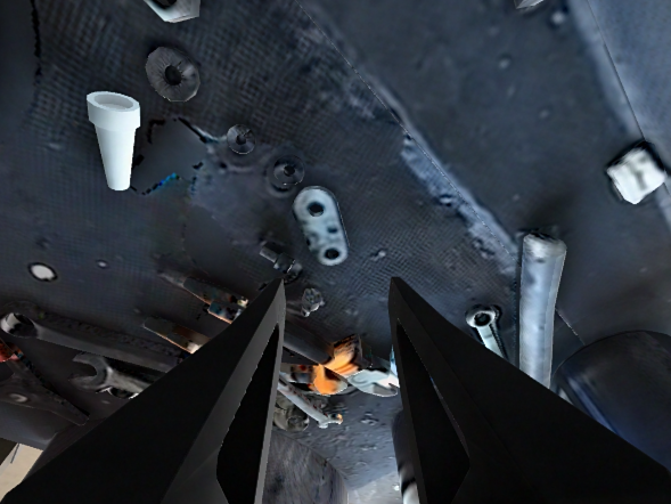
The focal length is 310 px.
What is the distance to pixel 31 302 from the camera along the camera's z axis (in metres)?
0.18

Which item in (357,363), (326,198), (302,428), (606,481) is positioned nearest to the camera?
(606,481)

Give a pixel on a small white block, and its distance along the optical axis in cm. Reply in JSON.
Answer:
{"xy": [640, 179], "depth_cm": 13.3}

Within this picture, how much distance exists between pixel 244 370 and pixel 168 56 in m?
0.11

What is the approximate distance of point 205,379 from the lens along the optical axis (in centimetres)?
5.9

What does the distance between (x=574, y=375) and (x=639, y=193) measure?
12.4cm

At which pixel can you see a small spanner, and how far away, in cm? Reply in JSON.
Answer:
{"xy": [485, 319], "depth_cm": 19.1}

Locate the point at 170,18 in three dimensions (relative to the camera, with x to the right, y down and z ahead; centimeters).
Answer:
(-5.5, -7.8, 9.7)

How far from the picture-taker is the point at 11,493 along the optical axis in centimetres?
4.0

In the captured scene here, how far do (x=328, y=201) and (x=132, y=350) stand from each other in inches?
5.96

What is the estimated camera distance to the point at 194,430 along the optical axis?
48 mm

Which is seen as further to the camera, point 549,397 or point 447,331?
point 447,331

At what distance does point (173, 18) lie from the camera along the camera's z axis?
9.7 cm

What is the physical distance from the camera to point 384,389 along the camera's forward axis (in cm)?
21.8

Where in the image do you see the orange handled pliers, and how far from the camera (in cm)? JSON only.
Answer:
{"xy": [330, 364], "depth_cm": 19.4}

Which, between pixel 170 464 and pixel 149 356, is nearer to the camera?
pixel 170 464

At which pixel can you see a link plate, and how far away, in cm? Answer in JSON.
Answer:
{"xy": [322, 224], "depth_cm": 14.9}

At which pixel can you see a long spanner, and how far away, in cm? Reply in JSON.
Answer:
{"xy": [121, 344], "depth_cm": 19.0}

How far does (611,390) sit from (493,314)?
77mm

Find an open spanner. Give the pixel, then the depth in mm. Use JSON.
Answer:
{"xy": [107, 367], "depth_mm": 201}

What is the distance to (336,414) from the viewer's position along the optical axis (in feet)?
0.80

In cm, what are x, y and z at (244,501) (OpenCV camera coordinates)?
(-2.2, 5.9, 8.1)

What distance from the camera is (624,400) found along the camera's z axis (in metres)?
0.18
